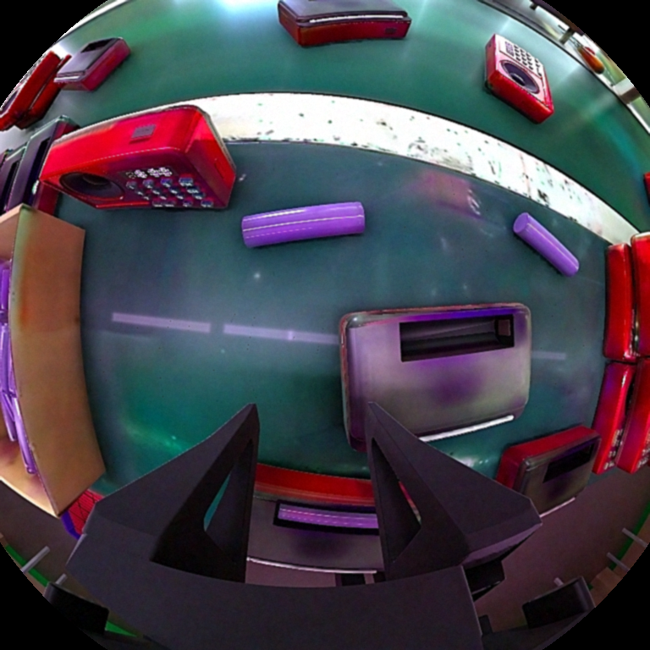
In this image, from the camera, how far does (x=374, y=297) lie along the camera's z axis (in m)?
0.153

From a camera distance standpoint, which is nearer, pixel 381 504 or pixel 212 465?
pixel 212 465

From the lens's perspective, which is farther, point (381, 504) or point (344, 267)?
point (344, 267)

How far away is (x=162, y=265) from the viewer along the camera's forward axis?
14.7 centimetres

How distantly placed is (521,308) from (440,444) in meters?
0.101

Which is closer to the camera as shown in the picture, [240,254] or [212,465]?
[212,465]

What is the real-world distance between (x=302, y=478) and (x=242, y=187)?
0.180 m

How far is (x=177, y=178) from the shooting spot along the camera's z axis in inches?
3.99

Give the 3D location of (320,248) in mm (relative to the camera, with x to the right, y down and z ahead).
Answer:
(-3, -44, 151)

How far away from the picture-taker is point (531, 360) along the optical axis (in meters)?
0.159

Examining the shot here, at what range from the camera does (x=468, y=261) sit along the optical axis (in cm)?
15.4

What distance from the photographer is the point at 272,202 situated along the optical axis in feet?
0.488

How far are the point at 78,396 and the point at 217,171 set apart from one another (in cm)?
18.4

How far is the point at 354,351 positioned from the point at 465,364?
5.8 centimetres

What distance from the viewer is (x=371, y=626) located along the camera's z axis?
0.020 metres

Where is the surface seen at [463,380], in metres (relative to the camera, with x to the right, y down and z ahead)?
(0.070, 0.028, 0.122)

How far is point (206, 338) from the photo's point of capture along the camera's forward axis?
150 mm

